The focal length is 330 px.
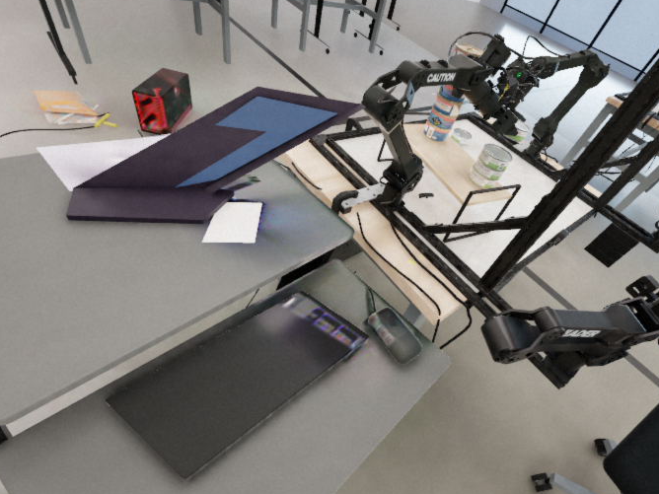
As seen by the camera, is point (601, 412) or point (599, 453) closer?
point (599, 453)

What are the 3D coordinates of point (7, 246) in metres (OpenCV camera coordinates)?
(-0.460, 0.000, 0.547)

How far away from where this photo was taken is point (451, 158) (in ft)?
3.284

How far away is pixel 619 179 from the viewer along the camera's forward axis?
1171 mm

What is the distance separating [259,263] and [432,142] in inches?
28.92

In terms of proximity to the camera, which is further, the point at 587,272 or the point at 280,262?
the point at 587,272

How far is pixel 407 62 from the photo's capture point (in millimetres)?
664

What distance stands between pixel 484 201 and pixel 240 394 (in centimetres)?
76.0

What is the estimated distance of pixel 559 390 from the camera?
5.057ft

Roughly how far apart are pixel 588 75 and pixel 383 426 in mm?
1468

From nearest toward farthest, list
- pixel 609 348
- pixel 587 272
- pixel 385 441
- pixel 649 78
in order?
pixel 649 78 → pixel 609 348 → pixel 385 441 → pixel 587 272

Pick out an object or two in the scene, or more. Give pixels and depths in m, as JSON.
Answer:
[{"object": "loose note", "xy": [238, 228], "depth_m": 0.648}, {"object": "mouse", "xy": [397, 348], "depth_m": 0.593}, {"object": "laptop", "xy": [169, 168], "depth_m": 0.644}, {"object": "black rectangular panel", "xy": [222, 386], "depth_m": 0.519}, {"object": "wooden shelf", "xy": [444, 164], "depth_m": 0.967}]

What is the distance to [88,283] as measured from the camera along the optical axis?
1.721ft

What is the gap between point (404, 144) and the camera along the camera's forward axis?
2.601 feet

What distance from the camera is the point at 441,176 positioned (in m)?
0.914

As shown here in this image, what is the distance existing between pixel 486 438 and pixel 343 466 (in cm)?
119.7

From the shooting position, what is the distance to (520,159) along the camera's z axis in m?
1.432

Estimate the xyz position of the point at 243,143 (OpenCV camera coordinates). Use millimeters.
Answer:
(-152, -191, 650)
